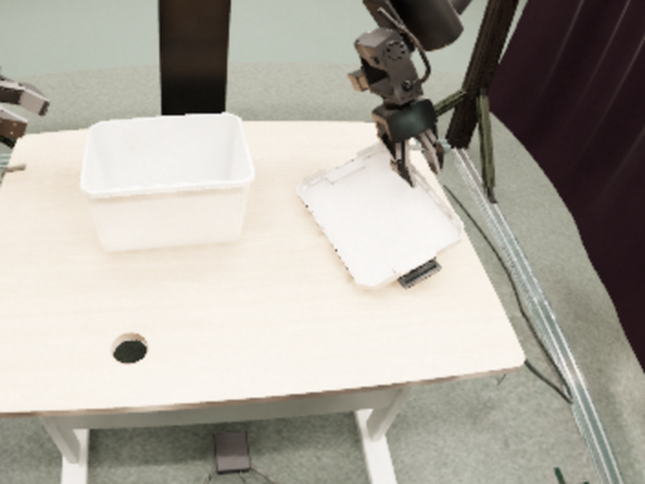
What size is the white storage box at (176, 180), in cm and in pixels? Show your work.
Real size ≈ 23.8 cm
Opposite edges: (80, 188), (254, 174)
Size in pixels = sqrt((254 - 80)^2 + (188 - 174)^2) = 175 px
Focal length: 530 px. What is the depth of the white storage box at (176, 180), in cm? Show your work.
Depth = focal length * real size / size in pixels = 530 * 23.8 / 175 = 72.1 cm
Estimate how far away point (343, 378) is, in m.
0.665
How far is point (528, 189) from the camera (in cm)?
200.4
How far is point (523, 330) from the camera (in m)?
1.539
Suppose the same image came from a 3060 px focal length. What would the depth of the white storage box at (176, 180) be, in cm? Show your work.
Depth = focal length * real size / size in pixels = 3060 * 23.8 / 175 = 416.2 cm
